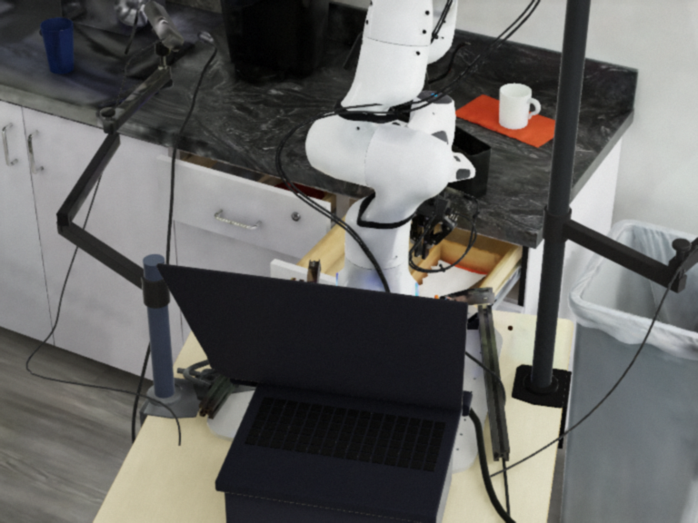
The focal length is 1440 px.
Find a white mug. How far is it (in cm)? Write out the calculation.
Position in the image: (513, 93)
Edge pixels: (519, 83), (519, 128)
Size in pixels = 128 - 83 = 45 px
Physical size ≈ 10.5 cm
Depth = focal length * physical size / size in pixels = 1440 * 10.5 / 45 = 336.0 cm
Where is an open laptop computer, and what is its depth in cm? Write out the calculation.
Position in the image: (348, 437)
Edge pixels: (292, 502), (320, 283)
Size in pixels = sqrt((320 - 292)^2 + (502 - 283)^2) = 221 px
Physical size ≈ 32.3 cm
Depth = focal length * physical size / size in pixels = 1440 * 32.3 / 221 = 210.5 cm
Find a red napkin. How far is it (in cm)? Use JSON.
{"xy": [536, 127], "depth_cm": 330.2}
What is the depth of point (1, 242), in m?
3.781
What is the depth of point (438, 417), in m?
2.177
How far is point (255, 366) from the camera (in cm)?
222.8
